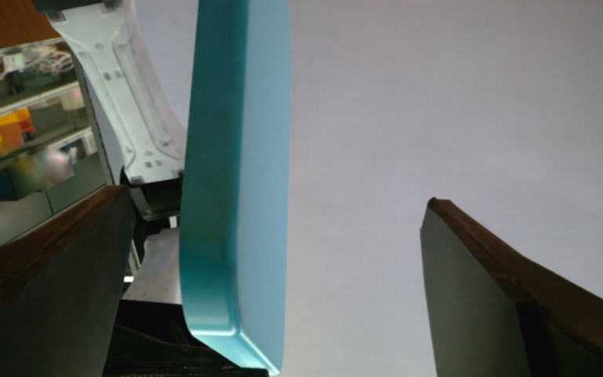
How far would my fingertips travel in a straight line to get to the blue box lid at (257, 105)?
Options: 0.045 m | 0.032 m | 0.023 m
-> 0.045 m
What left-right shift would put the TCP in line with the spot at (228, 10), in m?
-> Left 0.014 m.
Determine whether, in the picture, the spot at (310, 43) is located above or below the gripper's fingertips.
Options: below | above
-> above
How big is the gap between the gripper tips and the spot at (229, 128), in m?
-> 0.018 m.
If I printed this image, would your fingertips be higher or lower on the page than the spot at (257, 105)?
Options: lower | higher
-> lower
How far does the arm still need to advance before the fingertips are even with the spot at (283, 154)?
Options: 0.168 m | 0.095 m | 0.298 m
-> 0.095 m
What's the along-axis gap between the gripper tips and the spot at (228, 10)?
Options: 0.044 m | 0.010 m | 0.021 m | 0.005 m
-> 0.044 m
